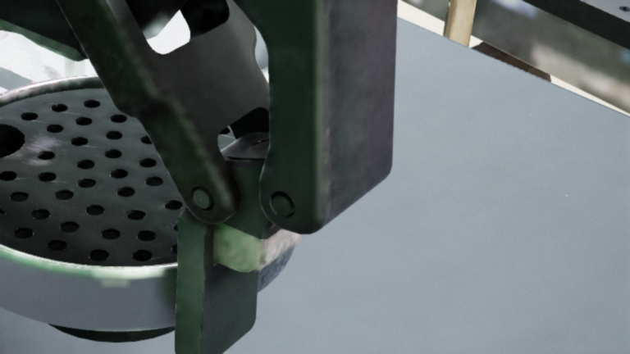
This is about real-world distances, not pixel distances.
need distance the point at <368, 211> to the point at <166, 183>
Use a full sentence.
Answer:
The point at <368, 211> and the point at <166, 183> are 151 millimetres apart.
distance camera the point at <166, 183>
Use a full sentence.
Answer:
Seen from the camera, the point at <166, 183> lies at a depth of 307 millimetres.
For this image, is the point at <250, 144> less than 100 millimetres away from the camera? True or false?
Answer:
False.
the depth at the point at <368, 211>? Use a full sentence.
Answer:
The image puts the point at <368, 211> at a depth of 448 millimetres.
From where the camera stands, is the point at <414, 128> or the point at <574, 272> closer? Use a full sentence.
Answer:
Between the point at <574, 272> and the point at <414, 128>, the nearer to the camera turns out to be the point at <574, 272>.
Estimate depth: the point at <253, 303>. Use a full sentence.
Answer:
From the lens, the point at <253, 303> is about 285 millimetres away.
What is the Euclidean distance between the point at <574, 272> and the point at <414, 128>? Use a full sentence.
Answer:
The point at <414, 128> lies at a distance from the point at <574, 272> of about 101 millimetres.
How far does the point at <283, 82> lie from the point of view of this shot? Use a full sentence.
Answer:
The point at <283, 82> lies at roughly 227 millimetres from the camera.
